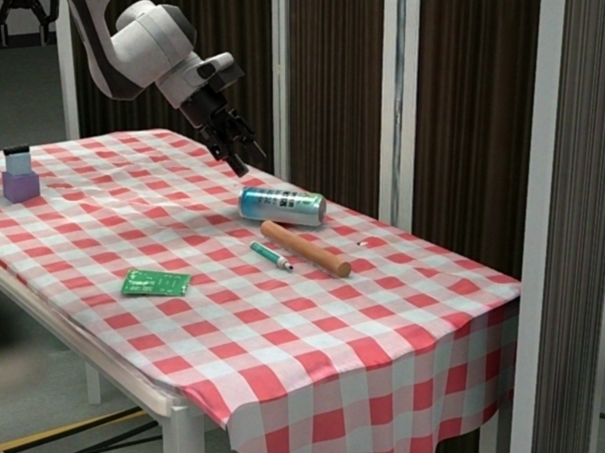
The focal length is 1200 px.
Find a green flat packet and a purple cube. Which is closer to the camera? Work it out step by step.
Green flat packet: at (151, 280), depth ≈ 181.1 cm
Purple cube: at (31, 187), depth ≈ 217.5 cm
Compare the depths: 181.1 < 217.5
Closer to the camera: green flat packet
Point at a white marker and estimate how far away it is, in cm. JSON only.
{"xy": [282, 261], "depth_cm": 189.7}
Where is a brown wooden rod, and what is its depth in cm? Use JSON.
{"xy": [284, 236], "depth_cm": 198.4}
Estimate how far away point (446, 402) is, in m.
1.753
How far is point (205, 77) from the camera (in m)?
2.024
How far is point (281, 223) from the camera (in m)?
2.115
